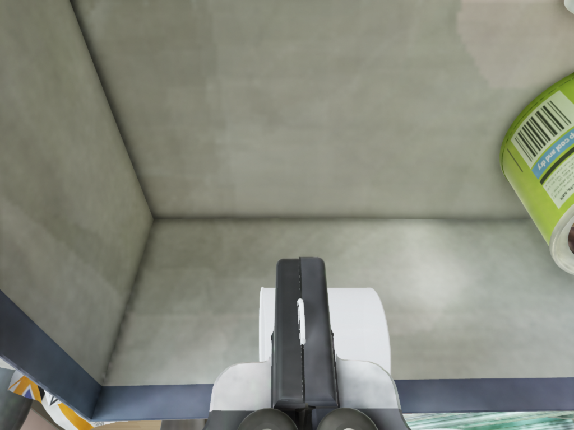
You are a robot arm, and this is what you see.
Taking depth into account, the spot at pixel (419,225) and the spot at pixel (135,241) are 17.0 cm apart.
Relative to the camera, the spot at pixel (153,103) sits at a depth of 18.2 cm.
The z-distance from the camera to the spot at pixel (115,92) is 17.8 cm.
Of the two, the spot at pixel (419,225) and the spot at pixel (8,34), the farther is the spot at pixel (419,225).
